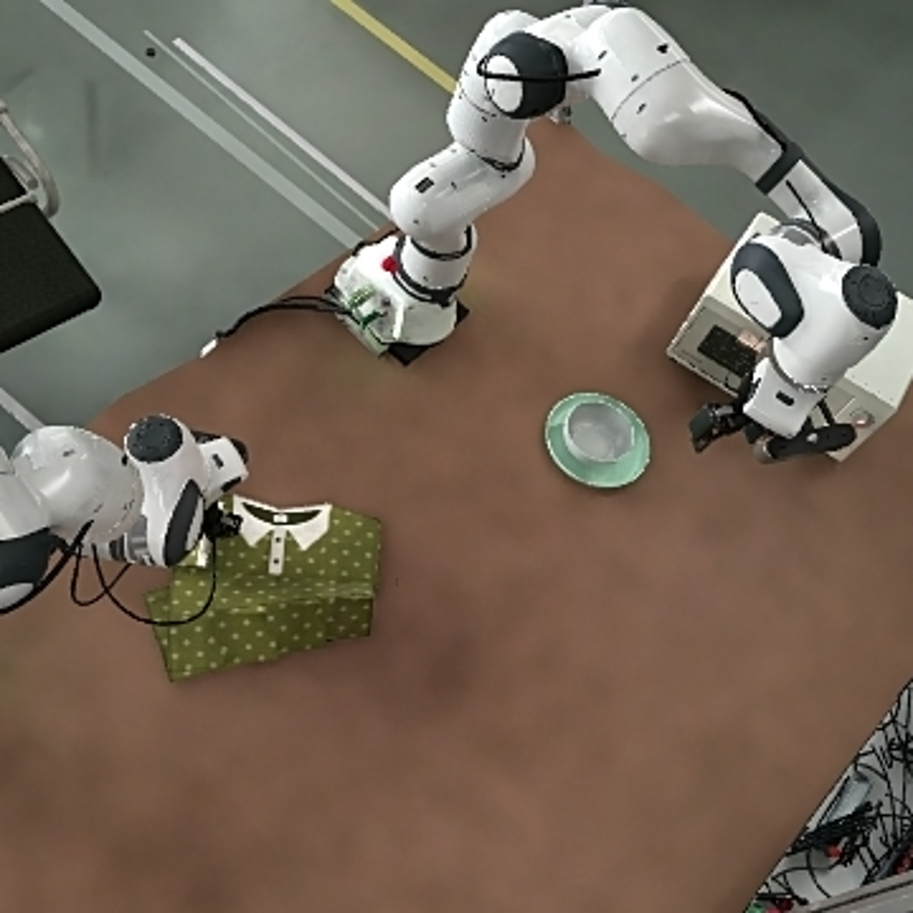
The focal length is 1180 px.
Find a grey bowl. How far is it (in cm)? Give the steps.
Position in the image: (604, 432)
Opposite edges: (573, 409), (622, 458)
Span in pixels = √((622 - 573)² + (458 - 409)²) = 69 px
True span ≈ 11.7 cm
Depth = focal length · true span / span in pixels = 1180 · 11.7 / 69 = 200.1 cm
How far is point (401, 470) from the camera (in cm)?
194.2
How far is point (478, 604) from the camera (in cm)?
184.7
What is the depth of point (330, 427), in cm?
196.0
